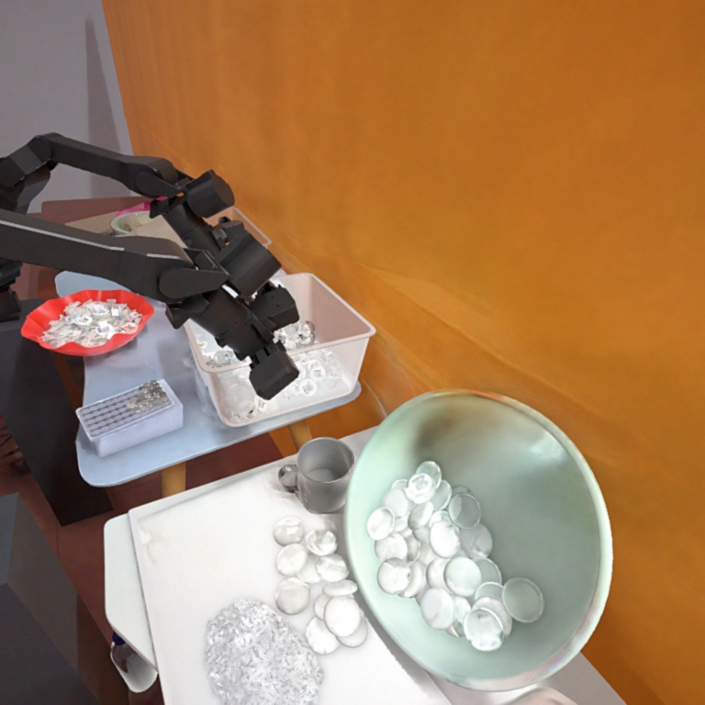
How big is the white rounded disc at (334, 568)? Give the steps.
True span ≈ 4.5 cm
Edges: (315, 568), (348, 568)
Apparent span = 348 - 315 = 33 px
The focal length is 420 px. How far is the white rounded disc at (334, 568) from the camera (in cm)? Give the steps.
Distance = focal length × true span / apparent span = 420 × 4.5 / 33 = 57.3 cm
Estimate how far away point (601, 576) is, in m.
0.389
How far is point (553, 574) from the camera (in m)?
0.494
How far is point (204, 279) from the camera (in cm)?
47.9
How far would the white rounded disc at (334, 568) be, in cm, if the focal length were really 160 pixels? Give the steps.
Distance = focal length × true span / apparent span = 160 × 4.5 / 33 = 21.8 cm
